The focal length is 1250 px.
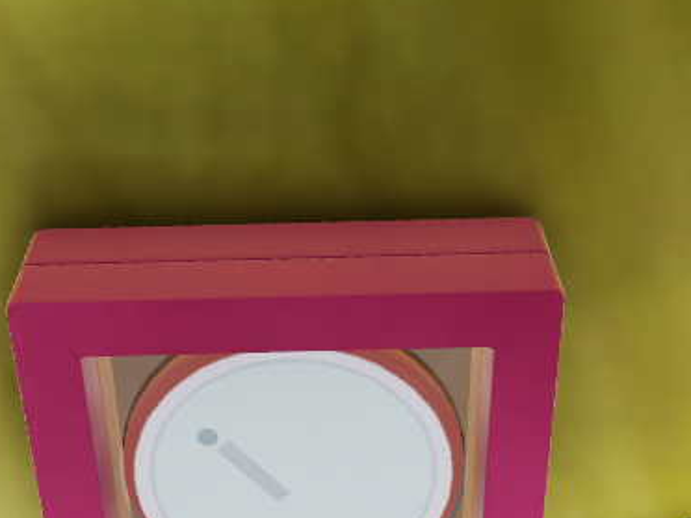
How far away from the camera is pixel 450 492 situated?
17.3 centimetres

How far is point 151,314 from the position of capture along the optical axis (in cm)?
14.9

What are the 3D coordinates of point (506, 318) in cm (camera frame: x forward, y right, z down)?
(15.1, 1.9, 0.7)

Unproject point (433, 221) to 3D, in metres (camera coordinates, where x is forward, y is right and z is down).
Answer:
(0.165, 0.012, -0.005)

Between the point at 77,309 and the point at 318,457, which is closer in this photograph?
the point at 77,309

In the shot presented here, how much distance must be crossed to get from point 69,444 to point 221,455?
0.022 m

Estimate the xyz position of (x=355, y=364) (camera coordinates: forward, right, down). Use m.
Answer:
(0.163, 0.001, 0.014)

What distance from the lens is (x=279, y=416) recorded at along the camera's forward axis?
0.167 meters

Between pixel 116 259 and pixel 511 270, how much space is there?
49 millimetres

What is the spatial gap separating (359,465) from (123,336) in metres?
0.040

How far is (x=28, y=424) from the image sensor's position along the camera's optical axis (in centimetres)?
15.7

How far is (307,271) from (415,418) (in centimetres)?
2.8

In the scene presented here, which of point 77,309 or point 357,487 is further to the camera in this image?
point 357,487

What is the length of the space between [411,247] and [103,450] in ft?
0.163

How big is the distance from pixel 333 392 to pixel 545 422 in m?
0.028

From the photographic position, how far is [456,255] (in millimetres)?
157

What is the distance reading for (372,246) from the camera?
0.159 m

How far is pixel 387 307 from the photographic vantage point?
0.150 m

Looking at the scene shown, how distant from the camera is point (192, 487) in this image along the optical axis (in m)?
0.172

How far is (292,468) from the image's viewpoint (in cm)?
17.1
